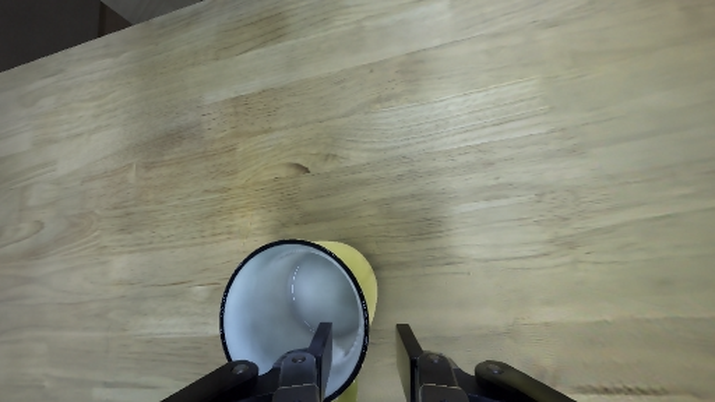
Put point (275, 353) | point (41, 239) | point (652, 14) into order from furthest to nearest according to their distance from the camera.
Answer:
point (41, 239) > point (652, 14) > point (275, 353)

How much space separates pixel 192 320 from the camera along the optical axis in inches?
9.99

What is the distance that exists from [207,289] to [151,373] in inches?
4.32

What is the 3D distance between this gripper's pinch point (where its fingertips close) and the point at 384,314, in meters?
0.09

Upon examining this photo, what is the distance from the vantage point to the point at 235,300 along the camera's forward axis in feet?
0.52

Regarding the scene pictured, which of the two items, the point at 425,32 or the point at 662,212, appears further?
the point at 425,32

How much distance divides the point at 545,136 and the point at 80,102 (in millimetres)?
550

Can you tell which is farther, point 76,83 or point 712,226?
point 76,83

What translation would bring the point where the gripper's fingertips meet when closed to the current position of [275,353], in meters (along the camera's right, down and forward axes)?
(-0.060, 0.031, 0.038)

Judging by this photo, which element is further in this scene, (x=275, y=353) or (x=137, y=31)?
(x=137, y=31)

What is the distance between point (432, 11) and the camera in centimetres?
23.5

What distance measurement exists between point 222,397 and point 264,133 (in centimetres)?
23.7

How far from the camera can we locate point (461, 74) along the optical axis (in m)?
0.22

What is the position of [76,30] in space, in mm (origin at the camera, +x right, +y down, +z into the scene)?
(-1166, -709, 999)

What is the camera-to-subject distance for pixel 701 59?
7.29 inches

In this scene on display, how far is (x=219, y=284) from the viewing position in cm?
25.1

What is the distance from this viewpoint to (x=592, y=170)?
19.2 cm

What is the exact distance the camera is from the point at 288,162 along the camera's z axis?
0.25 metres

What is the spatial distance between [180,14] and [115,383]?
43.9cm

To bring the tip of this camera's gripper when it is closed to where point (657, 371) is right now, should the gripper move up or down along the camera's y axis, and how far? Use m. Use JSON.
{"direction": "down", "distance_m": 0.045}

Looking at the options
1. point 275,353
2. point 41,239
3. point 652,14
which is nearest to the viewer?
point 275,353

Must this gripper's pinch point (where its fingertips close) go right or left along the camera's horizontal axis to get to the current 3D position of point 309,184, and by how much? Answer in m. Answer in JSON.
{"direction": "left", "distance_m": 0.052}

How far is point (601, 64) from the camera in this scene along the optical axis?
0.20 m

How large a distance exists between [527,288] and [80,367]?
479 mm

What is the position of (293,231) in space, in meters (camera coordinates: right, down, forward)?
(-0.063, 0.030, 0.240)

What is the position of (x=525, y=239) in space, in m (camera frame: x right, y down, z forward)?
(0.138, 0.031, 0.197)

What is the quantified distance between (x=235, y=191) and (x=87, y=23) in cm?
150.2
